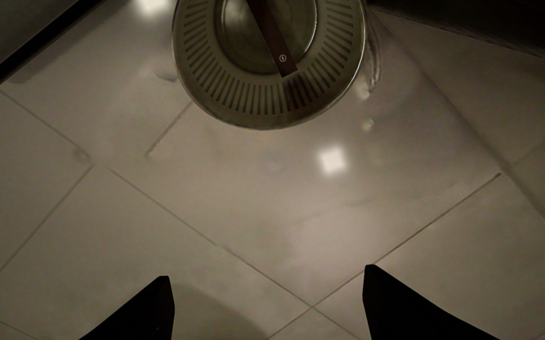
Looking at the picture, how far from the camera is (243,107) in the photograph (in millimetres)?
477

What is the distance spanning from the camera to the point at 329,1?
509 millimetres

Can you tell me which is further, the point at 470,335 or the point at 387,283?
the point at 387,283

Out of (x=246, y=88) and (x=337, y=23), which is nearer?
(x=337, y=23)

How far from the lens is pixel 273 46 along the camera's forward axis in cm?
59.4

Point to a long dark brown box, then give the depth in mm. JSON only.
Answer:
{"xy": [259, 9], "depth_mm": 582}

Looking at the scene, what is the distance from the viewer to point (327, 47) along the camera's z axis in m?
0.539

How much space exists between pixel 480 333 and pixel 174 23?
36.0cm

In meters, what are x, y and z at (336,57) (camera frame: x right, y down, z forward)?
(0.086, -0.150, 0.477)

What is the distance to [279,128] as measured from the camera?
1.338ft

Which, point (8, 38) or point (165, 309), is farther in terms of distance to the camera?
point (8, 38)

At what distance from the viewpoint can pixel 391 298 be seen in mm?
87

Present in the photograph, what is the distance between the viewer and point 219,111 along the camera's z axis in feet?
1.399

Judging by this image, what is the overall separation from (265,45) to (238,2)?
0.084m

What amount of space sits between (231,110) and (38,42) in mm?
329

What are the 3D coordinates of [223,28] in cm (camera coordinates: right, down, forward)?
(-8.8, -25.2, 63.5)

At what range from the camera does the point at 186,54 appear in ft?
1.385

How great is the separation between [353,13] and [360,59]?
6.6cm
